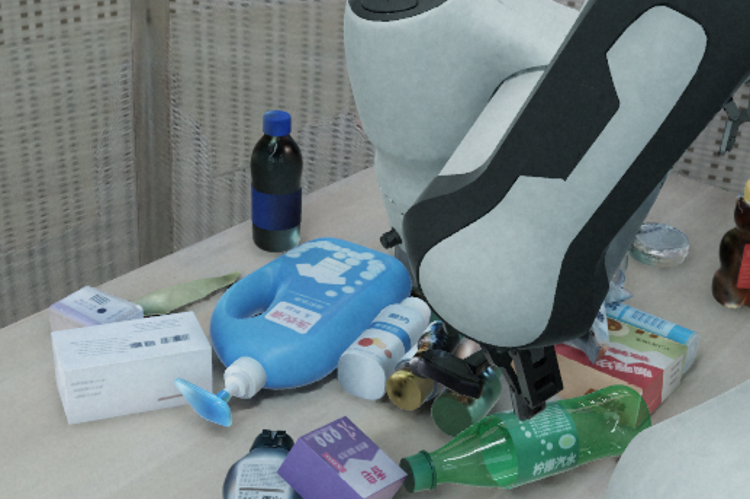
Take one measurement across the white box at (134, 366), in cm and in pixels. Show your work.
Physical span ~ 13.1 cm
Endpoints: (56, 378), (211, 355)
Span in pixels = sqrt((211 - 56)**2 + (378 - 355)**2) = 157 px
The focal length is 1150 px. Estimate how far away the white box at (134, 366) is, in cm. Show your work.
Distance = focal length * physical span / span in pixels = 1150 * 13.1 / 157 = 96.0 cm
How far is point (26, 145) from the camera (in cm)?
181.8
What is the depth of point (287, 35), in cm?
182.2
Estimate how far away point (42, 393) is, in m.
1.02
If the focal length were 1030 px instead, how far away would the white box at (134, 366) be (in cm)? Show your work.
Distance = focal length * physical span / span in pixels = 1030 * 13.1 / 157 = 85.9 cm
